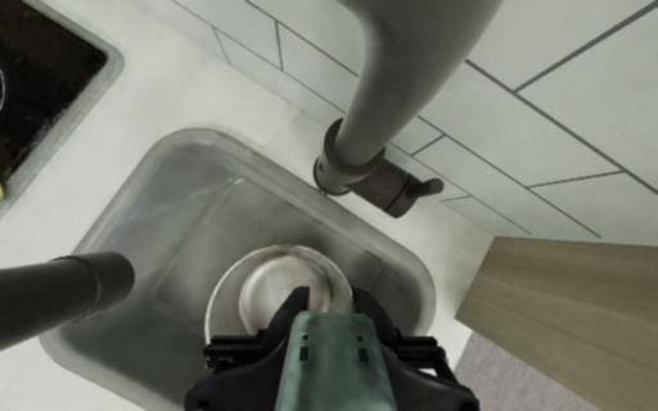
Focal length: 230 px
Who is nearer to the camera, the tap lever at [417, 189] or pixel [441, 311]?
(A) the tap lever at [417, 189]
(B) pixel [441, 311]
(A) the tap lever at [417, 189]
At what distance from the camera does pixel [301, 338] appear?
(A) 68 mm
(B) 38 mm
(A) 68 mm
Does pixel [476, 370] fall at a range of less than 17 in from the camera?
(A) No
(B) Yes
(A) No
